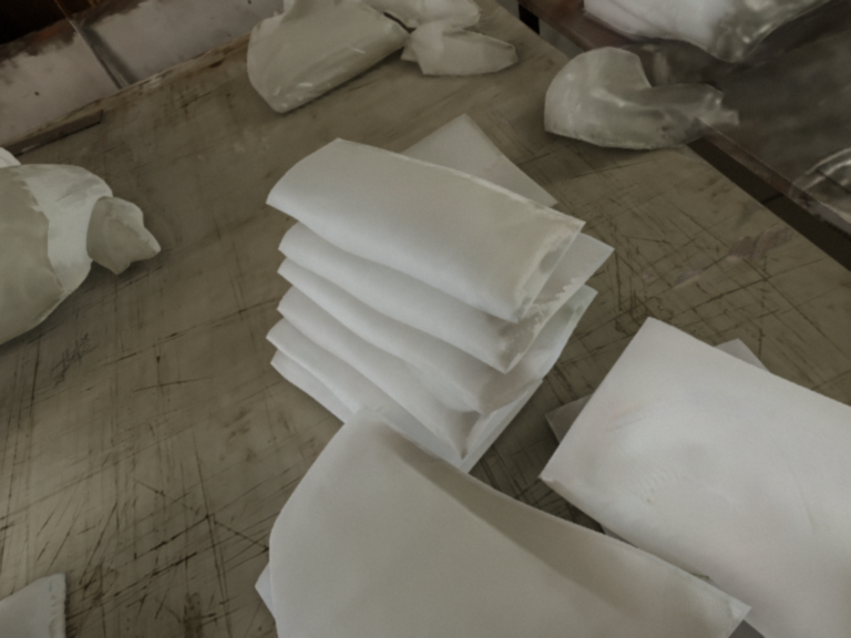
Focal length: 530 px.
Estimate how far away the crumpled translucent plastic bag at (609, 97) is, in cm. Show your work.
Actual size ≈ 24.6 cm
Edges: (552, 81), (695, 121)
Size in pixels = √((695 - 552)² + (121 - 81)²) = 148 px
Depth = focal length · actual size / size in pixels = 530 · 24.6 / 148 = 88.1 cm
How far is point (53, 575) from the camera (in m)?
0.66
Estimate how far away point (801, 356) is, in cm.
60.3
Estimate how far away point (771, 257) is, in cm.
68.5
